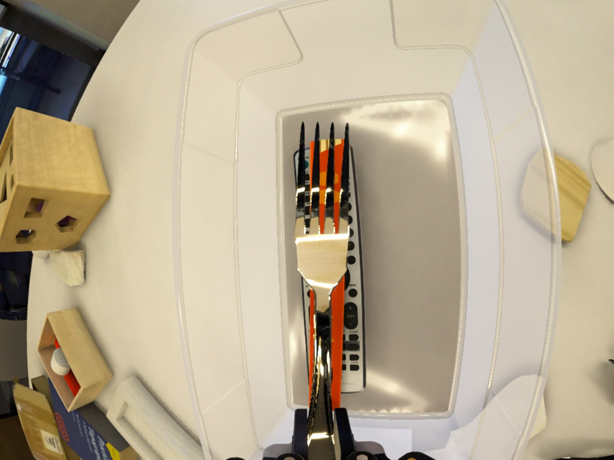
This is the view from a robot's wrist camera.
I want the one farther from the camera, the small wooden box @ (77, 341) or the wooden shape sorter cube @ (32, 166).
=> the small wooden box
Determine whether the white tray @ (156, 433) is located at a distance greater than 30 inches from the camera. Reply YES or NO.
=> NO
Pick the farther one: the metal fork @ (313, 251) or the surface at (54, 253).
=> the surface at (54, 253)
distance the wooden shape sorter cube @ (32, 166) and the metal fork @ (313, 251)
Roughly is fine.
=> 13 inches
Please tell me the depth of the surface at (112, 254) as seen from the camera. Roughly is fine.
=> 13 inches
Estimate depth: the surface at (327, 393). Roughly is fine.
=> 5 inches
Checking: how far is the surface at (124, 33) from my camera right now? Roughly is fine.
=> 14 inches
